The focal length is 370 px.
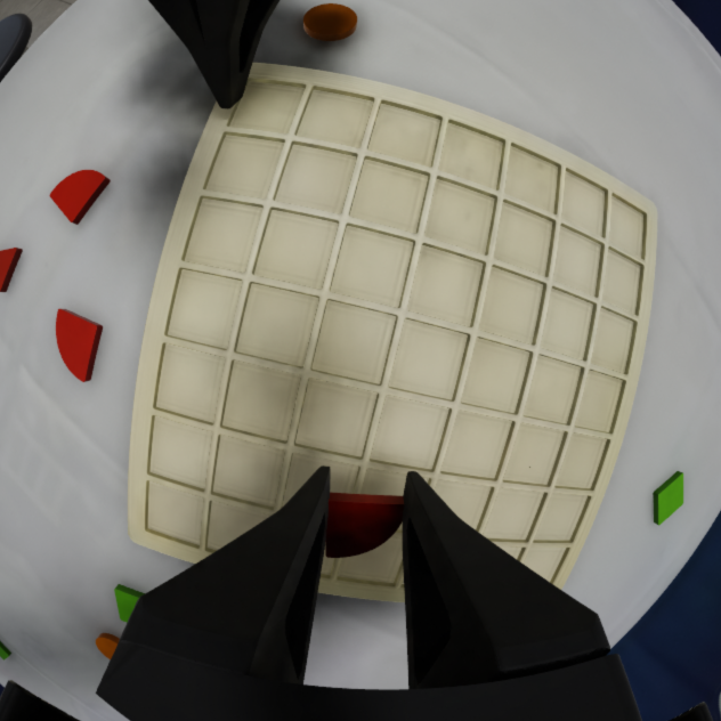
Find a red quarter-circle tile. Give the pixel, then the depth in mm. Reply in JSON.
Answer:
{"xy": [382, 518], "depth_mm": 110}

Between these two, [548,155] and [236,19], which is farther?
[548,155]

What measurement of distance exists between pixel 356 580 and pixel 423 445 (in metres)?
0.070

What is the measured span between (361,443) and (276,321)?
2.22 inches

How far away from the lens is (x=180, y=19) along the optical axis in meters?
0.069

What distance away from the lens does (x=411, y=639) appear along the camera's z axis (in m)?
0.077

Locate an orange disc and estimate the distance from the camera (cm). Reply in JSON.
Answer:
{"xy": [322, 22], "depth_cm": 12.0}

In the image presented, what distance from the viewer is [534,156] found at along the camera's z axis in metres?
0.136

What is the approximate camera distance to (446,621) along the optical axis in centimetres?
7.9

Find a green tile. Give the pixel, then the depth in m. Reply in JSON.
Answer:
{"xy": [667, 503], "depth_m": 0.156}

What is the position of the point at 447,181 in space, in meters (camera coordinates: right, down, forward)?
(0.035, -0.072, 0.134)

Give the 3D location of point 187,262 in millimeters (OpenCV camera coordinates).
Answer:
(-66, -37, 126)

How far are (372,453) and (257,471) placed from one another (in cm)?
4.6

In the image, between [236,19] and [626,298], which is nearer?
[236,19]

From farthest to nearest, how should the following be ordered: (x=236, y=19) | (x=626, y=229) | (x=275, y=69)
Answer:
1. (x=626, y=229)
2. (x=275, y=69)
3. (x=236, y=19)

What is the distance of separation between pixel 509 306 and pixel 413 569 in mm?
105

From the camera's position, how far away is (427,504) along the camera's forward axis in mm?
83

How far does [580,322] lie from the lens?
0.470ft

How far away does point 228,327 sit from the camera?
0.434 ft

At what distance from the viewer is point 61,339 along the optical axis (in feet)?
0.407
